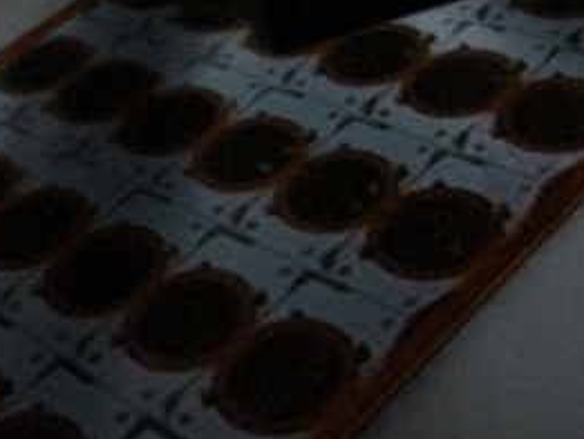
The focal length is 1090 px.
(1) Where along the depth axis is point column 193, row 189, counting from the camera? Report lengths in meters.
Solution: It's 0.167 m away.
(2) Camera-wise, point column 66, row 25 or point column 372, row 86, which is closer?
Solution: Point column 372, row 86, by the look of it.
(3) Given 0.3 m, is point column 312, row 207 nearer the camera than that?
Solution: yep
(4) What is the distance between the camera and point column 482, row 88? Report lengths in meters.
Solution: Depth: 0.172 m.
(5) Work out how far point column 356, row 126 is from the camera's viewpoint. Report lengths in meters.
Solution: It's roughly 0.171 m from the lens.
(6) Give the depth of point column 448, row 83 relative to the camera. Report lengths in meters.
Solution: Somewhere near 0.175 m.
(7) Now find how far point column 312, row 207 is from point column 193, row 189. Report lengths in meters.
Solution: Estimated: 0.020 m.
